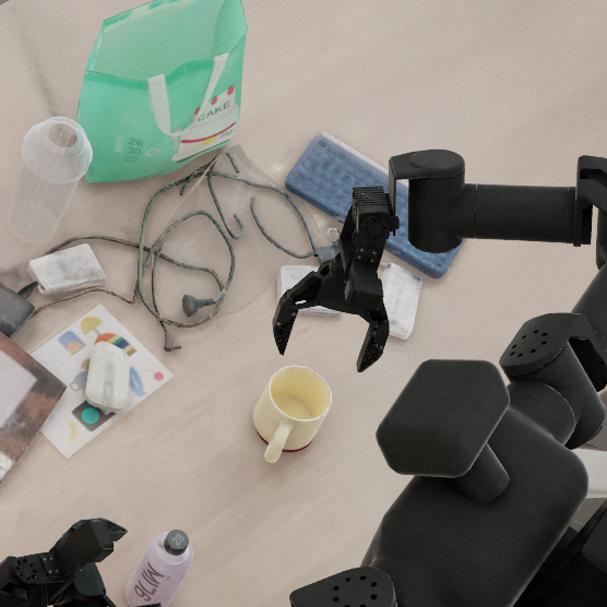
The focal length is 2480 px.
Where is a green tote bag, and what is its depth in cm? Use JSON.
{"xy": [163, 78], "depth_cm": 348.3}
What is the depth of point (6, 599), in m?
3.047
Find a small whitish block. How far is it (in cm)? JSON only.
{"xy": [58, 275], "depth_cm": 354.6}
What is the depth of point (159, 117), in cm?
353.9
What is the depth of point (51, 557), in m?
3.090
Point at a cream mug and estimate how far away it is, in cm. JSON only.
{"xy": [288, 411], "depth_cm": 354.4}
